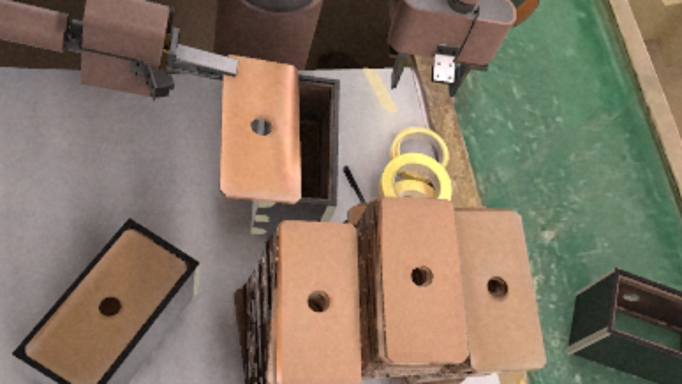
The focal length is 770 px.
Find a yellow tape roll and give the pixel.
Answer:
(423,132)

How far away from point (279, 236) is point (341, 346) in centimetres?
14.4

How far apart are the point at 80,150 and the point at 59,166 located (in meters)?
0.038

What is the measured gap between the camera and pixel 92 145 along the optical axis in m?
1.201

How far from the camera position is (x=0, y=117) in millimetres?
1192

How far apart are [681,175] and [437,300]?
78.8 centimetres

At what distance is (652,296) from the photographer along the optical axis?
117.8 centimetres

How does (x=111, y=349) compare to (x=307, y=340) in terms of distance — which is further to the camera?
(x=111, y=349)

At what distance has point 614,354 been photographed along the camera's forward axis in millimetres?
1164

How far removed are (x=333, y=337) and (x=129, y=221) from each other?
33.8cm

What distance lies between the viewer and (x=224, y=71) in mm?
934

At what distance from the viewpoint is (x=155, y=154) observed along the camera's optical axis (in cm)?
121.4

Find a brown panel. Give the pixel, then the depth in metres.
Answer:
(263, 169), 0.897 metres

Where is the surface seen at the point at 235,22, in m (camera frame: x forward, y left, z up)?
(1.319, 0.175, 0.286)

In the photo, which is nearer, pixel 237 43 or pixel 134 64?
pixel 134 64

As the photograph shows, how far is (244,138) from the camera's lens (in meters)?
0.909

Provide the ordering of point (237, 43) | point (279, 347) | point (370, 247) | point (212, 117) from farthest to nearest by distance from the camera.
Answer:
point (237, 43), point (212, 117), point (370, 247), point (279, 347)

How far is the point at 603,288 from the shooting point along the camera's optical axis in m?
1.160

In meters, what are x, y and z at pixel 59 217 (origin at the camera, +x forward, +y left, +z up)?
(1.145, 0.400, -0.037)
